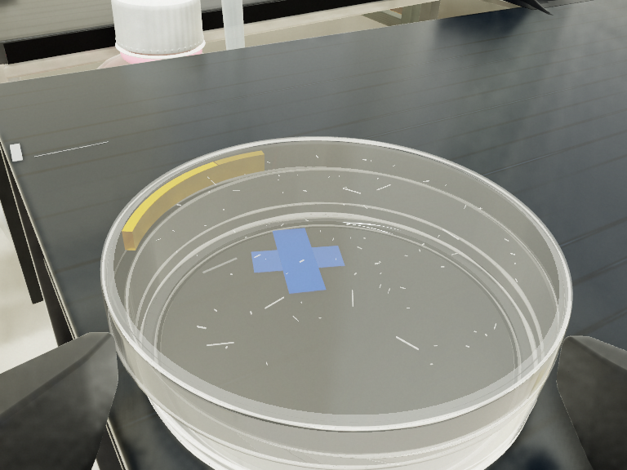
- Which lies at the greater depth: the surface at (63, 419) or the petri dish lid at (415, 302)? Reply in plain English.
- Probably the petri dish lid at (415, 302).
- Which lies at the greater depth: the surface at (35, 165) or the surface at (168, 16)? Reply in plain English.
- Probably the surface at (168, 16).
- Which lies at the greater depth: the surface at (497, 99) or the surface at (54, 302)? Reply in plain English.
- Probably the surface at (54, 302).
